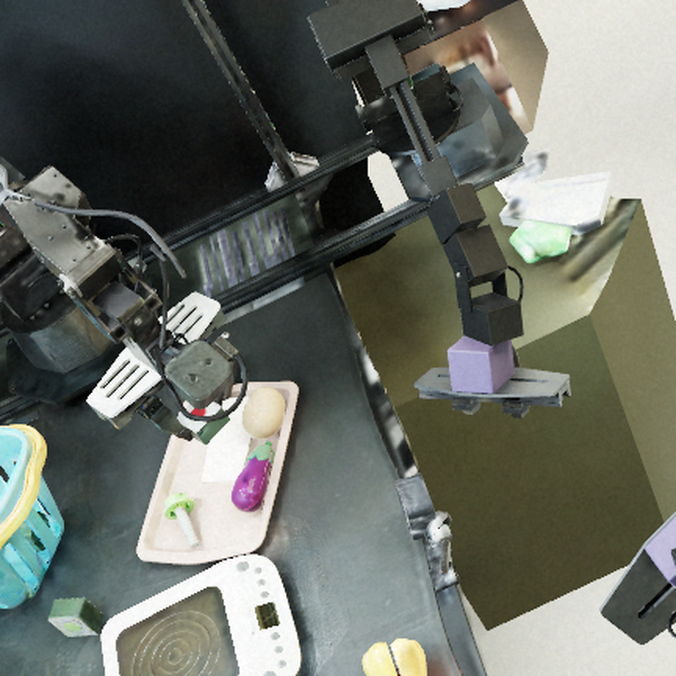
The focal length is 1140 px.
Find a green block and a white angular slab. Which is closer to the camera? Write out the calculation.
Green block: at (68, 617), depth ≈ 112.1 cm
White angular slab: at (556, 197), depth ≈ 158.2 cm
Compare the depths: 112.1 < 158.2
Closer to the camera: green block
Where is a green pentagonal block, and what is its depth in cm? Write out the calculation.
Pixel: (542, 238)
Opposite edges: (510, 237), (567, 248)
Apparent span = √((567 − 510)² + (248 − 237)²) = 58 px
True span ≈ 8.3 cm
Depth = focal length × true span ÷ apparent span = 1140 × 8.3 ÷ 58 = 163.1 cm
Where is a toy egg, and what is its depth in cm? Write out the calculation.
Pixel: (265, 410)
Opposite edges: (262, 386), (262, 439)
Apparent span = 439 − 386 = 53 px
True span ≈ 5.7 cm
Depth = focal length × true span ÷ apparent span = 1140 × 5.7 ÷ 53 = 122.6 cm
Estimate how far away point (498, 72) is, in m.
1.843
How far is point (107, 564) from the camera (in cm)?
120.1
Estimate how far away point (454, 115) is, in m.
1.339
